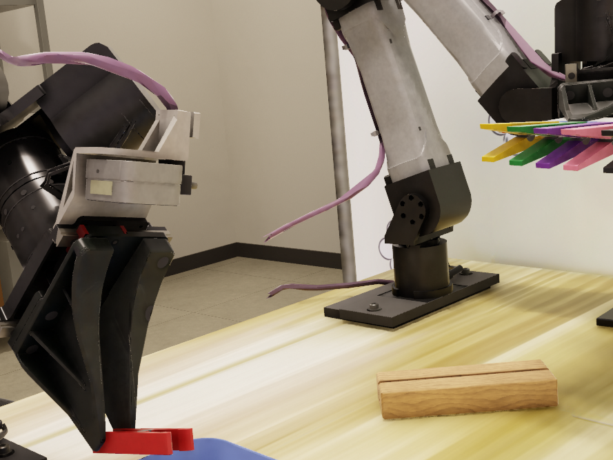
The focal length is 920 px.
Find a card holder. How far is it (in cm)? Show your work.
Pixel: (464, 391)
Opposite edges: (378, 395), (557, 382)
Size in pixels = √((557 − 378)² + (395 − 382)²) = 179 px
Physical size ≈ 14.2 cm
Distance = focal length × physical size / size in pixels = 920 × 14.2 / 179 = 73.0 cm
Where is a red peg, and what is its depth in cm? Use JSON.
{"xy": [153, 442], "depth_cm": 50.5}
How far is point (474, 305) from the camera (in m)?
1.036
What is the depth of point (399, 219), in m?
1.012
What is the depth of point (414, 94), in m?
1.006
